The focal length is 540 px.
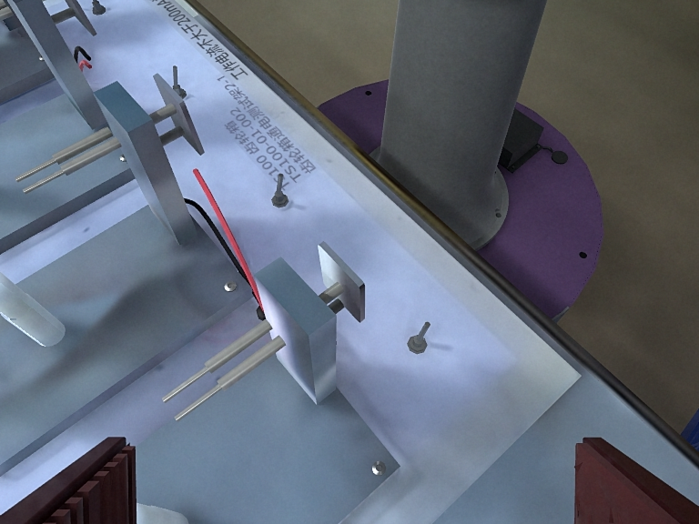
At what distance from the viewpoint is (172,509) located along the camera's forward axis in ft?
0.625

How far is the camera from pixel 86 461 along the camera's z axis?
10.1 centimetres

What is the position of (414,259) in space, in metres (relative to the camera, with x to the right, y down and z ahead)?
(0.031, -0.001, 0.252)

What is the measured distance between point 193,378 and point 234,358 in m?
0.082

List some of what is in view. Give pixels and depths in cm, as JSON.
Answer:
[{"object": "black cord", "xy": [217, 233], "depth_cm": 24.3}]

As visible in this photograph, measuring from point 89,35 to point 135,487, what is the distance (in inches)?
12.31

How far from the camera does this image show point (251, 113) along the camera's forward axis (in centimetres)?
29.9

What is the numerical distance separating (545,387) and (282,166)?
16.6cm

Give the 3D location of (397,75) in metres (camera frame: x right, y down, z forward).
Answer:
(0.057, -0.221, 0.636)

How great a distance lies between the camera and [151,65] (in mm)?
319

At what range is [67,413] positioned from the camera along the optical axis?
209mm

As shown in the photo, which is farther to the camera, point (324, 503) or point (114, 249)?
point (114, 249)

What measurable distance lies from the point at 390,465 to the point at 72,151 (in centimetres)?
16.0

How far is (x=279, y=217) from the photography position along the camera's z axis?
0.264 m

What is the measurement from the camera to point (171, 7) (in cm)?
34.6

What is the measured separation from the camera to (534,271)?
814 mm

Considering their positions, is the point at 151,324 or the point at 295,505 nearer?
the point at 295,505

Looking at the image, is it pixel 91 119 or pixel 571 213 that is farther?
pixel 571 213
